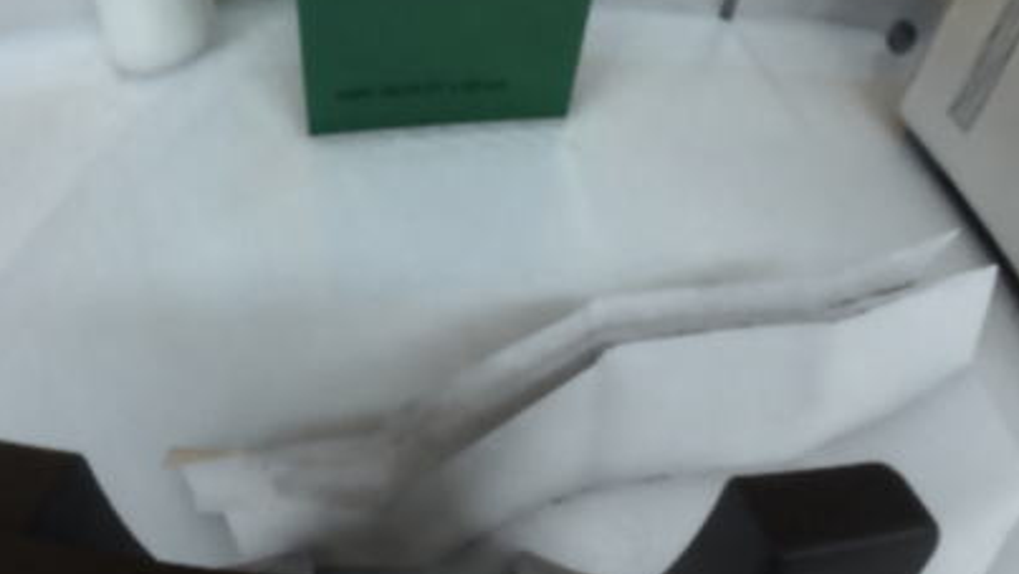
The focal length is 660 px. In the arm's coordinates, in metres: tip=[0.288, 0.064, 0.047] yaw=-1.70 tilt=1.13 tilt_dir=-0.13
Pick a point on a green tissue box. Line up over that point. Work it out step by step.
Green tissue box: at (481, 24)
Spot straight below the gripper: (416, 570)
Error right in the image ≈ 0.016 m
Error up in the image ≈ 0.187 m
Image right, in the arm's axes = (cos(yaw), sin(yaw)) = (cos(-1.70), sin(-1.70)) = (-0.129, -0.992)
Image up, in the arm's axes = (-sin(yaw), cos(yaw)) = (0.992, -0.129)
Move = error right · image right + error up · image up = 0.016 · (-0.129, -0.992) + 0.187 · (0.992, -0.129) = (0.183, -0.040) m
New position = tip + move = (0.288, 0.064) + (0.183, -0.040) = (0.471, 0.024) m
Distance to move = √(0.183² + (-0.040)²) = 0.187 m
Lined up already (within 0.02 m)? 0.187 ≥ 0.02, so no
